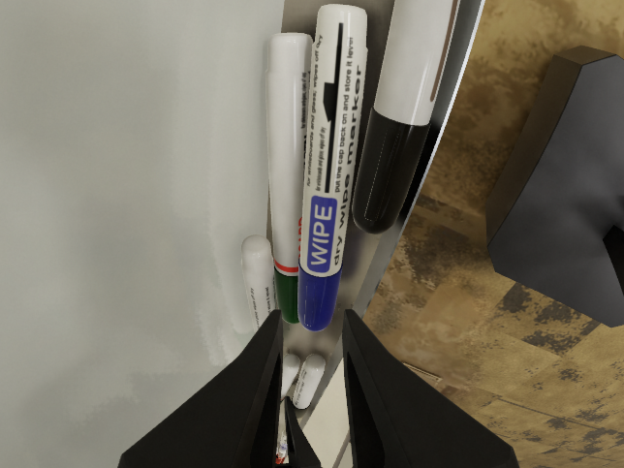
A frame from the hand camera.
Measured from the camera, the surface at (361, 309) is one hundred fifty-two millimetres away.
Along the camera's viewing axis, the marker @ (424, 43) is sixty-seven millimetres out.
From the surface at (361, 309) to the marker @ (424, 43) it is one hundred twenty-one millimetres.
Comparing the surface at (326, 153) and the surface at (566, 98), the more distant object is the surface at (566, 98).
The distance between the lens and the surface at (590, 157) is four hundred fifty-nine millimetres.
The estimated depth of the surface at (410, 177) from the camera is ninety-seven millimetres.
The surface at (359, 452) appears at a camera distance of seventy-eight millimetres.
